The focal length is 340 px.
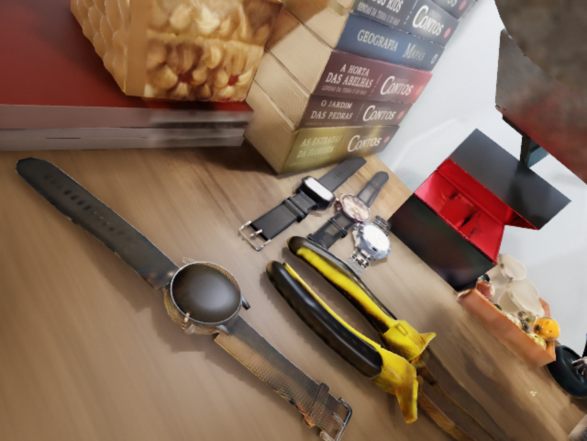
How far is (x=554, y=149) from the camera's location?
0.23 m

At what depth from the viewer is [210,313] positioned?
19.0 cm

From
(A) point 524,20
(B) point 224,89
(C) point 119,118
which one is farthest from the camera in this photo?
(B) point 224,89

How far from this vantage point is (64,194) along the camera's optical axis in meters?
0.20

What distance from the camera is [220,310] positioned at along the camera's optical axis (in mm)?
194

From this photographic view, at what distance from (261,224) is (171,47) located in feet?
0.47

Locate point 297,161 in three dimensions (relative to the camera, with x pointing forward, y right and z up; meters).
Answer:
(0.345, 0.004, 0.060)

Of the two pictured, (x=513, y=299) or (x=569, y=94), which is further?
(x=513, y=299)

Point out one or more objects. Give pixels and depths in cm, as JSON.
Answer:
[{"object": "dark strap watch", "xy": [203, 299], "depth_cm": 19.3}, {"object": "black square watch", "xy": [323, 191], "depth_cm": 33.7}, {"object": "book", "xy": [326, 25], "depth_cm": 26.8}]

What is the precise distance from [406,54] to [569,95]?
215mm

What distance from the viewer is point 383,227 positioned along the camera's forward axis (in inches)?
14.04

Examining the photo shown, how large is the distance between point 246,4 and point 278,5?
3.1 cm

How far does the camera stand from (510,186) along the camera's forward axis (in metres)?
0.31

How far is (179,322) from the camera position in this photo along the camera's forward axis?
0.607 feet

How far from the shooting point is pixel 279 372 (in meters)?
0.20

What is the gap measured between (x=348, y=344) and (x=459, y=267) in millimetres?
186

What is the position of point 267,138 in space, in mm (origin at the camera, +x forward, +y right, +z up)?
(339, -26, 82)

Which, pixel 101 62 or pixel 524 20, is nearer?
pixel 524 20
